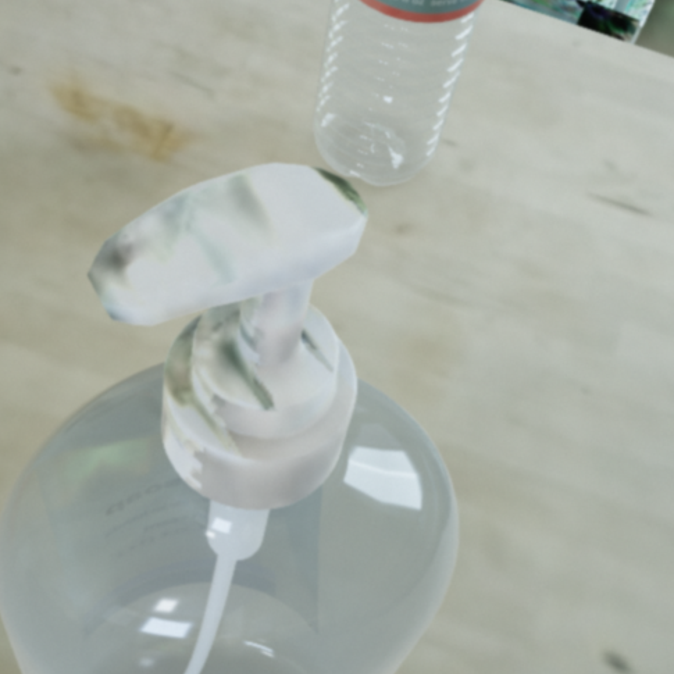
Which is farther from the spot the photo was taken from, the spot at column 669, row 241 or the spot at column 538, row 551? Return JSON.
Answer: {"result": "spot at column 669, row 241"}
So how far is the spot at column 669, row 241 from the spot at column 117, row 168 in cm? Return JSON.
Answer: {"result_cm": 25.7}
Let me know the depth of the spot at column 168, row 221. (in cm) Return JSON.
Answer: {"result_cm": 11.8}
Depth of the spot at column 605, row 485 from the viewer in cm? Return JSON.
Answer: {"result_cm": 41.3}
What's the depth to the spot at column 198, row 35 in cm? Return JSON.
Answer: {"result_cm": 52.8}
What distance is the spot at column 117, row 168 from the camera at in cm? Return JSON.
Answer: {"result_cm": 47.2}
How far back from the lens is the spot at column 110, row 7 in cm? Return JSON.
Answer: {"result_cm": 53.0}
